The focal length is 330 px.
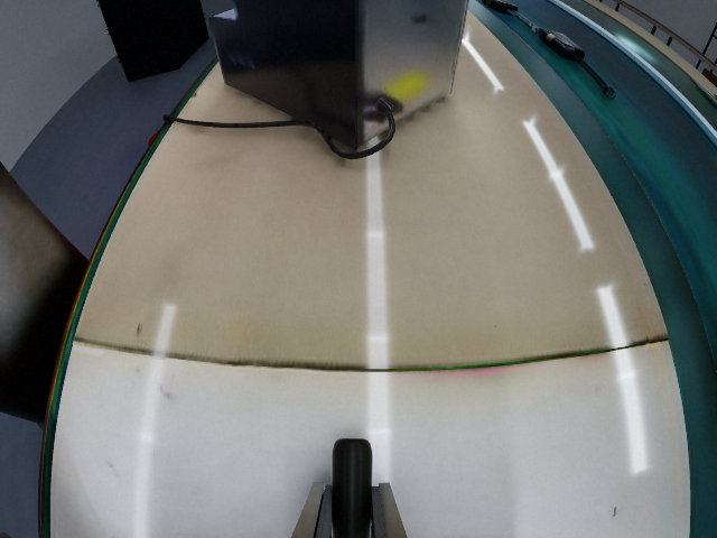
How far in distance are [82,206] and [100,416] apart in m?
1.825

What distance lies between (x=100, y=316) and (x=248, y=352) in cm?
10.5

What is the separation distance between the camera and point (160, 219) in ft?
0.639

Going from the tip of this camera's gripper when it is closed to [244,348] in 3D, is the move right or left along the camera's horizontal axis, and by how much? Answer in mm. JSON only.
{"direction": "left", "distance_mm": 53}

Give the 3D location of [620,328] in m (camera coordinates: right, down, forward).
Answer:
(0.159, 0.036, 0.154)

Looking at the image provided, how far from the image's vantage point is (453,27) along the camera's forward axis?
0.658 ft

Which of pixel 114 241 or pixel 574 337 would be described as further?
pixel 114 241

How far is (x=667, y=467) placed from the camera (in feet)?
0.348

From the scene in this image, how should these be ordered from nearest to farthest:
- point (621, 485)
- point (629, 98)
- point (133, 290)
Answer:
point (621, 485)
point (133, 290)
point (629, 98)

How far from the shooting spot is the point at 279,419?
13.4 cm

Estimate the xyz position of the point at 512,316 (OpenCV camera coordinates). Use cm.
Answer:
(8.2, 2.5, 16.1)

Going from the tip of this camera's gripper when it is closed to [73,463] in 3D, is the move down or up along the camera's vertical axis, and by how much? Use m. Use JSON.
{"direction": "down", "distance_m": 0.019}

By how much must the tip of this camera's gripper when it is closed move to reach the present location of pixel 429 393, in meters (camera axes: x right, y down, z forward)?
(0.035, -0.032, 0.036)

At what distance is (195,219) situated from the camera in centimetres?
19.4

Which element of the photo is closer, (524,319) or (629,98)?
(524,319)

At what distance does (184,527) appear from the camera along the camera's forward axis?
0.340 ft

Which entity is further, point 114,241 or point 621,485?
point 114,241

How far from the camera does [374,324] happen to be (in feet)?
0.522

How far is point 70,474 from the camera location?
10.6cm

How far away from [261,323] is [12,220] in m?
0.172

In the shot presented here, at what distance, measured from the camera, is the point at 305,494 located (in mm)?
117

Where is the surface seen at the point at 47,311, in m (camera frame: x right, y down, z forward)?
(-0.215, 0.029, 0.155)

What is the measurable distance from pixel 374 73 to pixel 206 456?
0.229 m

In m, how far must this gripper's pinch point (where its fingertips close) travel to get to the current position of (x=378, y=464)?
0.023

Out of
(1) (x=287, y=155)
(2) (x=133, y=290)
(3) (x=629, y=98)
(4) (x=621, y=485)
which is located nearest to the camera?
(4) (x=621, y=485)

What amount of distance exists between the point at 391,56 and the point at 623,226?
211mm

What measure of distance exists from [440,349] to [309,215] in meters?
0.107
